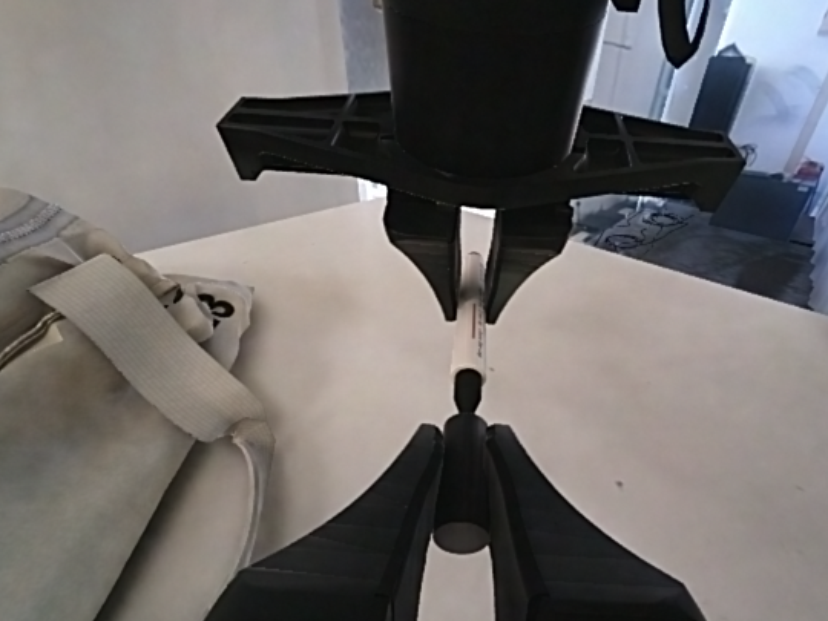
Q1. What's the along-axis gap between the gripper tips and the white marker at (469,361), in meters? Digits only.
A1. 0.030

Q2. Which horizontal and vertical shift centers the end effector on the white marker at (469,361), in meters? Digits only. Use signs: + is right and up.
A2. (0.001, 0.017)

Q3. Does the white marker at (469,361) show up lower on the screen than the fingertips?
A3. no

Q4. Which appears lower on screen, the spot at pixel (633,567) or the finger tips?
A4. the spot at pixel (633,567)

